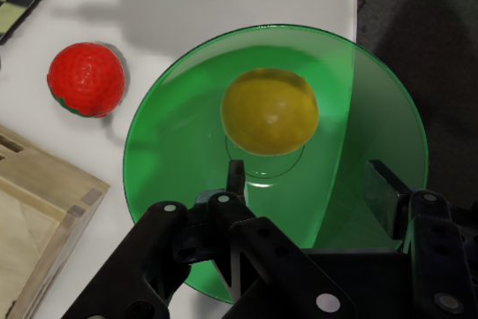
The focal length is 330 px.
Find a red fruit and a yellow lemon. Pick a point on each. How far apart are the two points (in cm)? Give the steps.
Red fruit: at (93, 70), depth ≈ 19.6 cm
Yellow lemon: at (261, 123), depth ≈ 18.4 cm
Difference in the image plane ≈ 10.4 cm
Depth difference = 19.6 − 18.4 = 1.2 cm
Distance = √(difference in the image plane² + depth difference²) = √(10.4² + 1.2²) = 10.5 cm
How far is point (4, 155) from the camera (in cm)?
21.4
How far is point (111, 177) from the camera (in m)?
0.253
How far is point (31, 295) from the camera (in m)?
0.218
